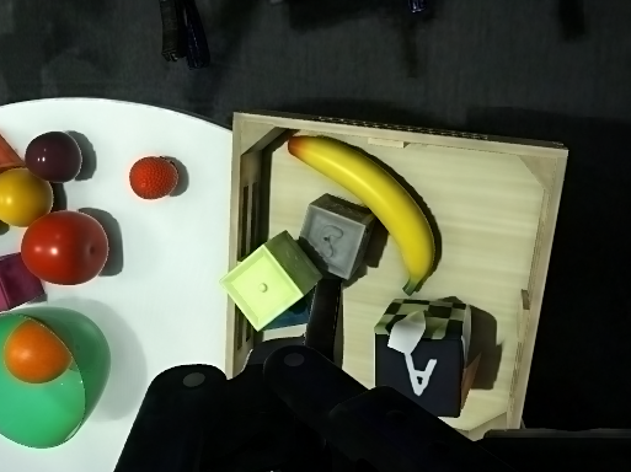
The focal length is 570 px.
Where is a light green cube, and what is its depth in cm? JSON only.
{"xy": [260, 278], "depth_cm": 47.0}
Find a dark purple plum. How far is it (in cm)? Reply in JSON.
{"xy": [62, 151], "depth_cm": 57.1}
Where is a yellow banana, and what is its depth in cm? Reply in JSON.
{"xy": [352, 175], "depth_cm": 50.4}
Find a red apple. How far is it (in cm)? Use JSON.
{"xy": [69, 258], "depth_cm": 56.2}
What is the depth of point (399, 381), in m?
0.488
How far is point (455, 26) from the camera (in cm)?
119.4
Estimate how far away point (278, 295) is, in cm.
46.8
